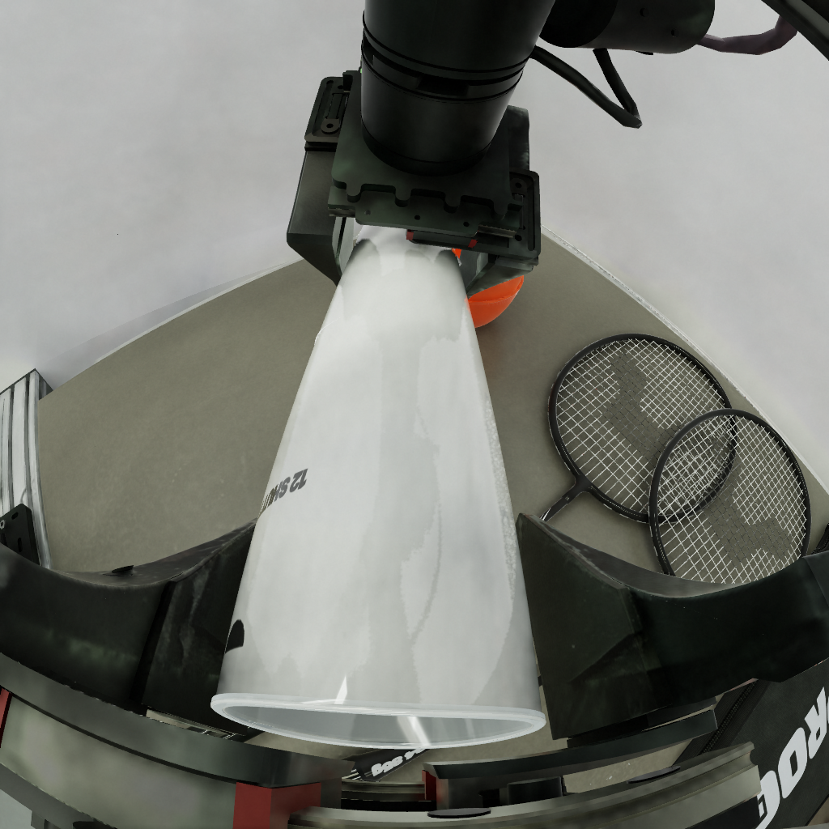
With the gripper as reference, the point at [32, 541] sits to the left.
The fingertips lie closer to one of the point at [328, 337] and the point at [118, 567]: the point at [328, 337].
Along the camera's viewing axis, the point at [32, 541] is 26.0 centimeters out.
